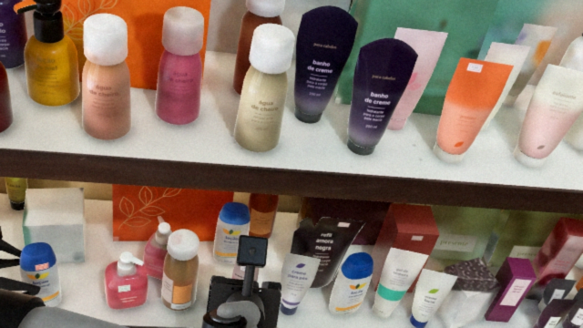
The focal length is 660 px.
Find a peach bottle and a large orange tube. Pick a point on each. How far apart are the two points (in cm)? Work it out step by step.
Peach bottle: pixel (97, 117), depth ≈ 86.3 cm
Large orange tube: pixel (470, 100), depth ≈ 91.6 cm
Offset in the image plane ≈ 50.5 cm
Depth offset = 91.6 - 86.3 = 5.3 cm
Straight-line distance = sqrt(offset in the image plane^2 + depth offset^2) = sqrt(50.5^2 + 5.3^2) = 50.8 cm
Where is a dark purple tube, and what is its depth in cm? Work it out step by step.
Location: (373, 76)
Edges: (352, 87), (397, 103)
Span in the image = sqrt((397 - 352)^2 + (103 - 87)^2) = 48 px
Real span ≈ 6.8 cm
Depth = focal length * real span / span in the image = 660 * 6.8 / 48 = 93.5 cm
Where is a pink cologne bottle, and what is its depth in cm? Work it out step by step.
Location: (178, 100)
Edges: (176, 124), (184, 6)
Span in the image = sqrt((184 - 176)^2 + (124 - 6)^2) = 118 px
Real span ≈ 16.6 cm
Depth = focal length * real span / span in the image = 660 * 16.6 / 118 = 92.8 cm
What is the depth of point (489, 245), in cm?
136.9
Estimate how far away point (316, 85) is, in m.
0.951
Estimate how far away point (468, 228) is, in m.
1.311
